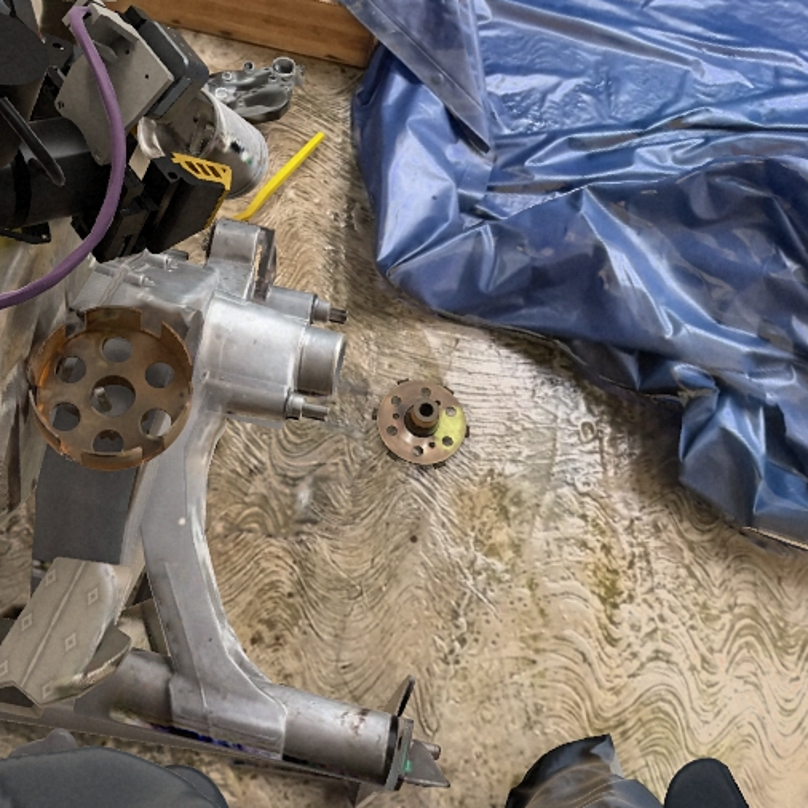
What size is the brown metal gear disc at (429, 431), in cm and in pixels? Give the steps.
Actual span ≈ 9.5 cm
Opposite edges: (385, 394), (454, 452)
Apparent span = √((454 - 385)² + (452 - 394)²) = 90 px
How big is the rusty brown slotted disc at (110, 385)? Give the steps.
Actual span ≈ 11.1 cm
Opposite edges: (110, 304), (110, 470)
Apparent span = 470 - 304 = 166 px
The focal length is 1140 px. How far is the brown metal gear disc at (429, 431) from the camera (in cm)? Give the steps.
Distance from the camera = focal length · actual span / apparent span = 1140 · 9.5 / 90 = 120.3 cm
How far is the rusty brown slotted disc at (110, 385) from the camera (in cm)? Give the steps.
Distance from the camera = focal length · actual span / apparent span = 1140 · 11.1 / 166 = 76.2 cm
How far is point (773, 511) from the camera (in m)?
1.112
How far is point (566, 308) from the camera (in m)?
1.218
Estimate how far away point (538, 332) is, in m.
1.237
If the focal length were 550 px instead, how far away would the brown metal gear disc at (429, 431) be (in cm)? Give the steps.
Distance from the camera = focal length · actual span / apparent span = 550 · 9.5 / 90 = 58.1 cm
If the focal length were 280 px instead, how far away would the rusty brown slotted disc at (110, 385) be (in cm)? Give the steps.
Distance from the camera = focal length · actual span / apparent span = 280 · 11.1 / 166 = 18.7 cm
